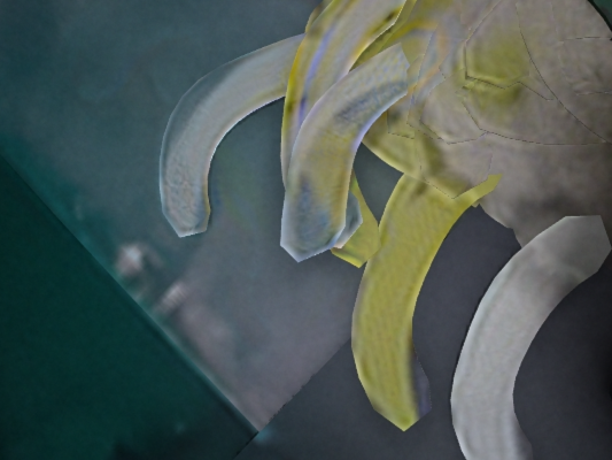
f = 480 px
the spot at (x=586, y=411) z distance from camera: 10.7cm
depth of the yellow curved strip seen at (x=421, y=212): 11.9cm
the white curved strip seen at (x=579, y=257) distance from viewpoint: 10.8cm
the spot at (x=555, y=162) depth value: 11.1cm
the spot at (x=311, y=14) depth from viewpoint: 13.1cm
3D dist the spot at (x=611, y=451) to the yellow curved strip seen at (x=421, y=212): 6.8cm
camera-to-translucent curved strip seen at (x=312, y=225) distance: 11.5cm
